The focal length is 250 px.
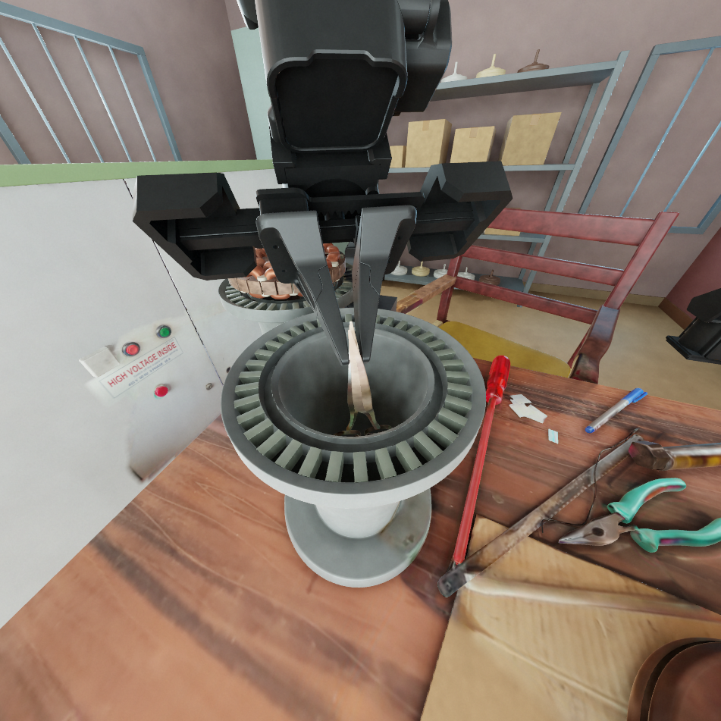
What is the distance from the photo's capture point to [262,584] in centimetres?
21.5

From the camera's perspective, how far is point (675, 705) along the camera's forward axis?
143 mm

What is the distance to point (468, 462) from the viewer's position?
297mm

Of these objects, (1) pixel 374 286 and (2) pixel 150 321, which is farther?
(2) pixel 150 321

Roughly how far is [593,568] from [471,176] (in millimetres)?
316

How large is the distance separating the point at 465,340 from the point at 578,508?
76.1cm

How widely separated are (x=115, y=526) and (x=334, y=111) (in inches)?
14.95

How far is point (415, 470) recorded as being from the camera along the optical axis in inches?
4.32

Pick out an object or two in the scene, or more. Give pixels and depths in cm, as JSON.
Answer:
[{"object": "green handled pliers", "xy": [606, 524], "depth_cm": 24.1}, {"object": "metal scissors", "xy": [361, 381], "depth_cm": 14.6}, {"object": "chair", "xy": [585, 226], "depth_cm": 71.9}, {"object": "long red handled screwdriver", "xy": [494, 388], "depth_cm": 35.7}, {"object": "hacksaw blade", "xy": [565, 497], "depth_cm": 26.6}]

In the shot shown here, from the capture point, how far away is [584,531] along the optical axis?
0.237 meters

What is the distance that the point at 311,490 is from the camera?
0.101 m

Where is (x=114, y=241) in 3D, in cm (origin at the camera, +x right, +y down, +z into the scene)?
(-47.9, -23.3, 46.5)

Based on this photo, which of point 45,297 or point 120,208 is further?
point 120,208

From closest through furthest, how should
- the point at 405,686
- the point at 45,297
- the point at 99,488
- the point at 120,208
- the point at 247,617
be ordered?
the point at 405,686 < the point at 247,617 < the point at 45,297 < the point at 120,208 < the point at 99,488

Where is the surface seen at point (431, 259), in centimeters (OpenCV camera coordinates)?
(5.2, -7.5, 18.3)

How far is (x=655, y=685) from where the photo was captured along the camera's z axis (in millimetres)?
152

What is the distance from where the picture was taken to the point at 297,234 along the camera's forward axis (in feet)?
0.380

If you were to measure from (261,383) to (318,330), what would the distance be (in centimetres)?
6.7
